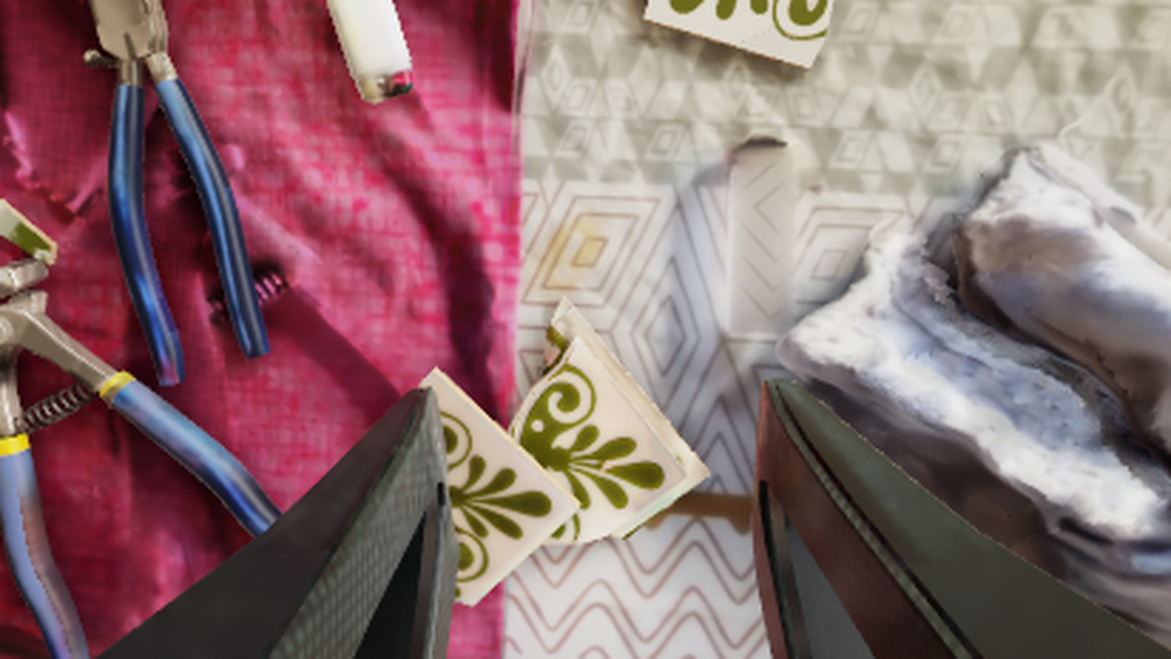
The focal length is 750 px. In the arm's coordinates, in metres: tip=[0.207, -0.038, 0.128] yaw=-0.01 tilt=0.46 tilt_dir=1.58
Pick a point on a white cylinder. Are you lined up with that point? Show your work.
White cylinder: at (368, 7)
Going straight down, the gripper lands at: (586, 254)
Gap right in the image ≈ -0.083 m
Gap up in the image ≈ 0.103 m
Image right, in the arm's axes = (cos(yaw), sin(yaw)) = (cos(-0.01), sin(-0.01)) = (1.000, -0.010)
Image up, in the arm's axes = (-sin(yaw), cos(yaw)) = (0.010, 1.000)
Move = gap right × image right + gap up × image up = -0.083 × (1.000, -0.010) + 0.103 × (0.010, 1.000) = (-0.082, 0.104) m
New position = tip + move = (0.207, -0.038) + (-0.082, 0.104) = (0.125, 0.066) m
Distance to move = √((-0.082)² + 0.104²) = 0.132 m
Lined up (within 0.02 m)? 0.132 ≥ 0.02, so no
